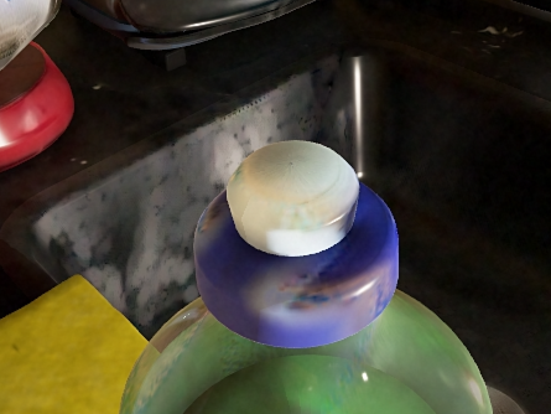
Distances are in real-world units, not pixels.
1. Report the point-to-point distance between the point at (x=463, y=150) and the point at (x=360, y=280). Answer in a sentence.
The distance of the point at (x=463, y=150) from the point at (x=360, y=280) is about 0.462 m.
2. Hey, which is nearer the camera, the point at (x=175, y=3) or the point at (x=41, y=332)? Answer in a sentence.
In this photo, of the point at (x=175, y=3) and the point at (x=41, y=332), the one closer to the camera is the point at (x=41, y=332).
3. What is the Euclidean distance between the point at (x=240, y=223) and the point at (x=175, y=3)? Answer in a sentence.
In the real scene, the point at (x=240, y=223) and the point at (x=175, y=3) are separated by 0.421 m, point to point.
4. Is the gap between the camera and the point at (x=240, y=223) smaller than 0.065 m? True or false?
False
5. At what distance from the camera does the point at (x=275, y=308) appear? Answer in a sentence.
The point at (x=275, y=308) sits 0.095 m from the camera.
